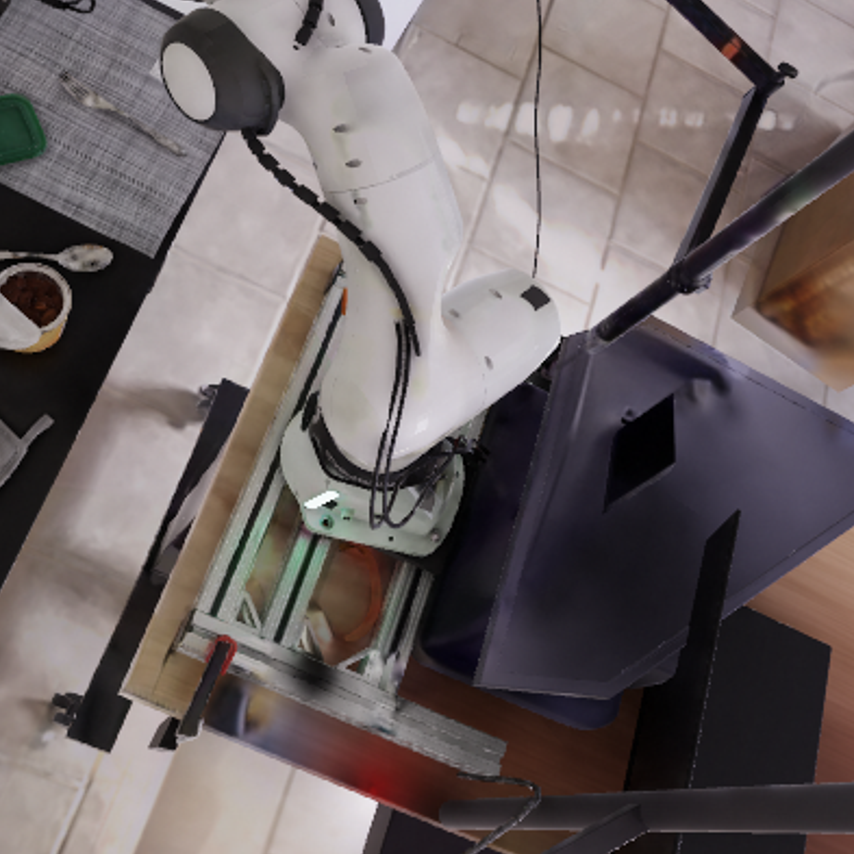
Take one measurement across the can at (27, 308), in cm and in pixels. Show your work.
Actual size ≈ 10.2 cm
Edge pixels: (27, 263), (27, 354)
Apparent size = 354 - 263 = 91 px
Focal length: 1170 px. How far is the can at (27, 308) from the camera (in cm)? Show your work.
Depth = focal length × actual size / apparent size = 1170 × 10.2 / 91 = 131.1 cm
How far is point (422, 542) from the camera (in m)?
1.35
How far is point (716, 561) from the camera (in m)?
1.31
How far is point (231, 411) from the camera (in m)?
2.02
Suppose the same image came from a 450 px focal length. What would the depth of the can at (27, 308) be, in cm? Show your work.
Depth = focal length × actual size / apparent size = 450 × 10.2 / 91 = 50.4 cm
